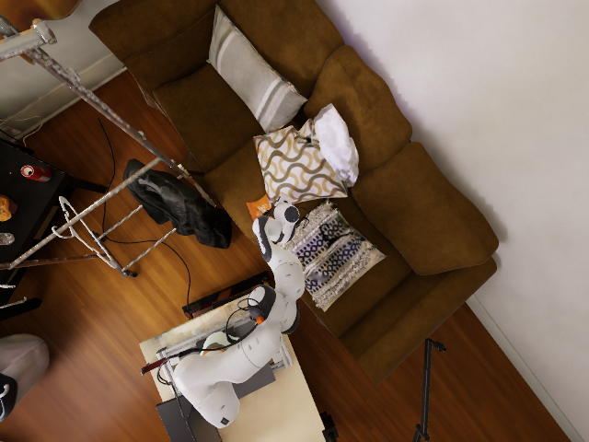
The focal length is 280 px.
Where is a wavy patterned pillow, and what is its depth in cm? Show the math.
Position in the image: (291, 152)
Edges: (291, 125), (309, 199)
Span in the image = √((309 - 291)² + (199 - 125)²) = 76 px
Actual span ≈ 41.5 cm
Depth = focal length × actual span / span in the image = 280 × 41.5 / 76 = 152.9 cm
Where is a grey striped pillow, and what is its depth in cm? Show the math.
Position in the image: (247, 68)
Edges: (211, 37), (290, 120)
Span in the image = √((290 - 211)² + (120 - 37)²) = 115 px
Actual span ≈ 59.4 cm
Depth = focal length × actual span / span in the image = 280 × 59.4 / 115 = 144.6 cm
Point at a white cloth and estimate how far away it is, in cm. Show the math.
Position in the image: (337, 154)
Edges: (321, 110), (353, 184)
Span in the image = √((353 - 321)² + (184 - 110)²) = 81 px
Actual span ≈ 40.1 cm
Depth = focal length × actual span / span in the image = 280 × 40.1 / 81 = 138.6 cm
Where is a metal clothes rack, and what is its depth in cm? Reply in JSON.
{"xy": [32, 40], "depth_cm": 41.6}
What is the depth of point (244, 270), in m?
2.03
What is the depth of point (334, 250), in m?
1.50
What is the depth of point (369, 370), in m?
1.44
